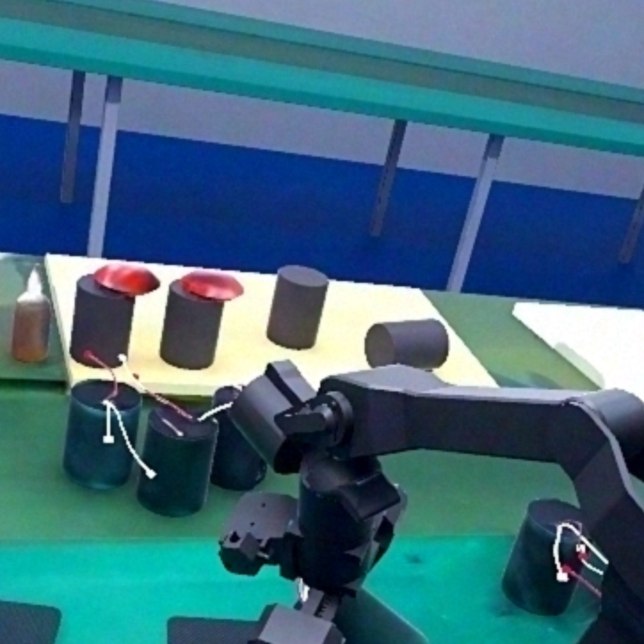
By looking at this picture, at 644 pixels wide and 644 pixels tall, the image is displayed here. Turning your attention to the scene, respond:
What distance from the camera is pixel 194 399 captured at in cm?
141.1

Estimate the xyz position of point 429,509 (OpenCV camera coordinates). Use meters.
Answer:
(0.129, 0.226, 1.284)

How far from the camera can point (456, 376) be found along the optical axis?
5.144 ft

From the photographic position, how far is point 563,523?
3.512ft

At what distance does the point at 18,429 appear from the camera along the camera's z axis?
4.136 ft

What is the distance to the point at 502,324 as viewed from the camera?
1845 mm

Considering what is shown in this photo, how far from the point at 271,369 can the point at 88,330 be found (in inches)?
23.84

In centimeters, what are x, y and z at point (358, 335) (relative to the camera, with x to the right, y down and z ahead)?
(5.5, 2.2, 163.0)

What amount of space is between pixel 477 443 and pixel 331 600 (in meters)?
0.237

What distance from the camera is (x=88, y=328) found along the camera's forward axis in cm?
133.9

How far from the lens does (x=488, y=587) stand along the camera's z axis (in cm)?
112.4

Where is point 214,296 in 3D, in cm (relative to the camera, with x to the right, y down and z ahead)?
(-13.4, -3.1, 137.1)

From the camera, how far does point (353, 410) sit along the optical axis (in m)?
0.689

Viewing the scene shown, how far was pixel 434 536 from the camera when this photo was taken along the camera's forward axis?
3.922 ft

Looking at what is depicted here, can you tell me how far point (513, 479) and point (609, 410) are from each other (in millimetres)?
856
